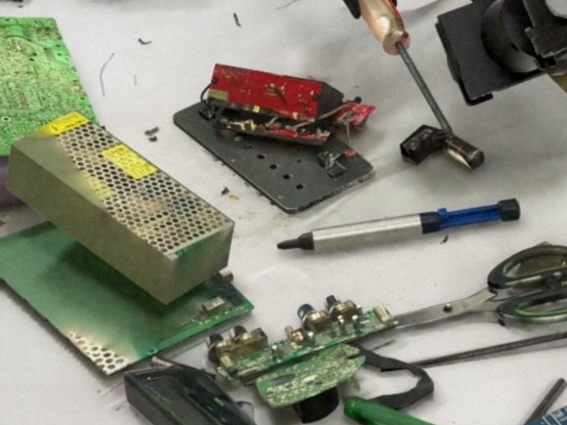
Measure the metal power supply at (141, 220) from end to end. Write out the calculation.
Actual span ≈ 18.4 cm
Edges: (24, 135), (215, 274)
Span in pixels = √((215 − 24)² + (274 − 135)²) = 236 px
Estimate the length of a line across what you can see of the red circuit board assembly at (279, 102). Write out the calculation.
Actual span ≈ 5.1 cm
Edges: (273, 138), (285, 75)
Span in pixels = √((285 − 273)² + (138 − 75)²) = 64 px
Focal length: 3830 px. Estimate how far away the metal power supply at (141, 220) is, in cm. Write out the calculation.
Distance = focal length × actual span / span in pixels = 3830 × 18.4 / 236 = 298.6 cm
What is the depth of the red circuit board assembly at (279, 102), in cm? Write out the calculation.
Distance = focal length × actual span / span in pixels = 3830 × 5.1 / 64 = 305.2 cm
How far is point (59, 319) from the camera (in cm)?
286.2
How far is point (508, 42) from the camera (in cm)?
269.7
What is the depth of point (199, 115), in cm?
307.1
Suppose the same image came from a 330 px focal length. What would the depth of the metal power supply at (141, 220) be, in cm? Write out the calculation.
Distance = focal length × actual span / span in pixels = 330 × 18.4 / 236 = 25.7 cm
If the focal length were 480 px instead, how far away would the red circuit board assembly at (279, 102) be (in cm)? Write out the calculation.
Distance = focal length × actual span / span in pixels = 480 × 5.1 / 64 = 38.2 cm
